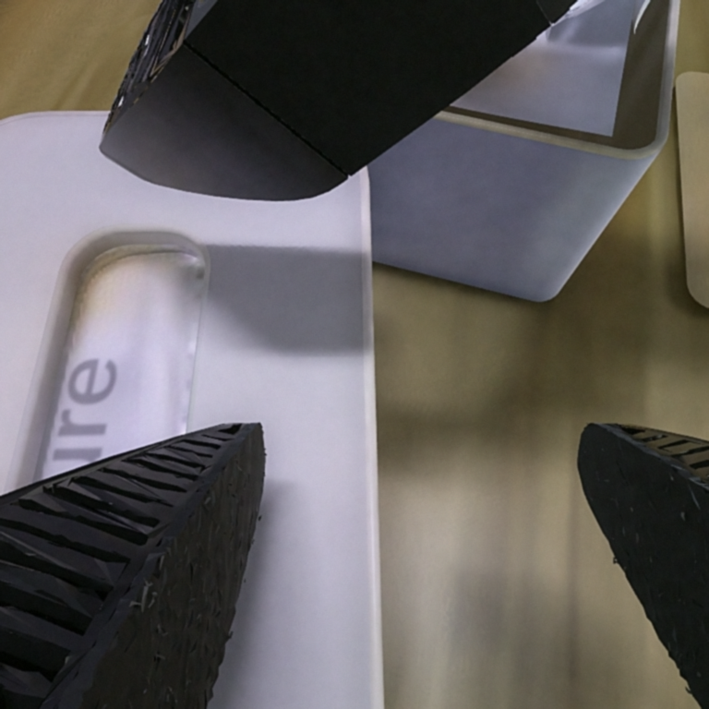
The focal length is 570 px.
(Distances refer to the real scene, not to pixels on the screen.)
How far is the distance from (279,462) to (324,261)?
48 millimetres

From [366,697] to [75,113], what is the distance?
0.505ft

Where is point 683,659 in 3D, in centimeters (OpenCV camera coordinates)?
(3.7, 3.4, 6.5)

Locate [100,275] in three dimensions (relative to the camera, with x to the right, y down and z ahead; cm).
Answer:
(-6.3, -2.0, 14.3)

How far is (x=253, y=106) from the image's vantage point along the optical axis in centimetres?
6.9

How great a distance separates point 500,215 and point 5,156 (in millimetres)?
143

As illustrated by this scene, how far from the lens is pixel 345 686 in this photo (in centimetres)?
9.6

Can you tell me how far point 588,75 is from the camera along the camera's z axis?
174 millimetres

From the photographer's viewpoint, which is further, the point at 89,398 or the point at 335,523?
the point at 89,398

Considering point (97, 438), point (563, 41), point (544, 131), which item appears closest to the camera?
point (97, 438)

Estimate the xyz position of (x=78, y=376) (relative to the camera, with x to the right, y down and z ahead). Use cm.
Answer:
(-6.2, 0.5, 13.0)

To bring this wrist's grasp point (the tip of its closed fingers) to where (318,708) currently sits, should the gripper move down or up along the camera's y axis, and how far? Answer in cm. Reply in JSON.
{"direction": "down", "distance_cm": 4.4}

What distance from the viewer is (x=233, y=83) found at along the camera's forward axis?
0.07 m

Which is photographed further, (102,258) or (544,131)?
(544,131)

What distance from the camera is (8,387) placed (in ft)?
0.39

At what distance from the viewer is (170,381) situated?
127 mm

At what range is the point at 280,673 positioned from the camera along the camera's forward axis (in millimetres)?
97

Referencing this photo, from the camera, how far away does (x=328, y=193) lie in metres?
0.14

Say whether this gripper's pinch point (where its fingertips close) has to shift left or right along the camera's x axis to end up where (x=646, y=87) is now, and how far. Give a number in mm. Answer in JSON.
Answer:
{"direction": "right", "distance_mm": 81}

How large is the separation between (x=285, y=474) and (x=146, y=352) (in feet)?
0.15

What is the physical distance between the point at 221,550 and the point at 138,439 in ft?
0.21

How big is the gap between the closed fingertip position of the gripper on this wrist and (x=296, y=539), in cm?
3.2

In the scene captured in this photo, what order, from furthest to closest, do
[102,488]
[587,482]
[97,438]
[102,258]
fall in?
[102,258] → [97,438] → [587,482] → [102,488]

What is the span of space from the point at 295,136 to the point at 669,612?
7.3 centimetres

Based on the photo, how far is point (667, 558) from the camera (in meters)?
0.07

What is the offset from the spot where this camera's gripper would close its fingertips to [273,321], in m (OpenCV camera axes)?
(-0.029, -0.021, 0.031)

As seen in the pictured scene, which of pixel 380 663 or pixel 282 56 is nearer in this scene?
pixel 282 56
